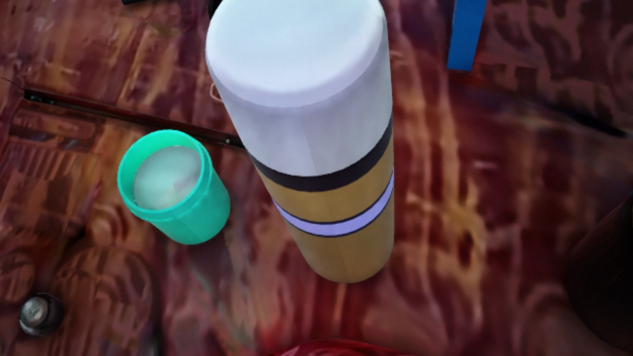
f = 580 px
Question: what is distance of the green cup seen at (x=156, y=169) to the camera
I need it in cm.
Answer: 39.2 centimetres

Question: Report the depth value at the yellow spray can seen at (x=341, y=228). I need it in cm.
Answer: 28.6 centimetres

Question: Between the green cup seen at (x=156, y=169) and the yellow spray can seen at (x=341, y=228), how far is it (cm)?
Answer: 16.5 centimetres

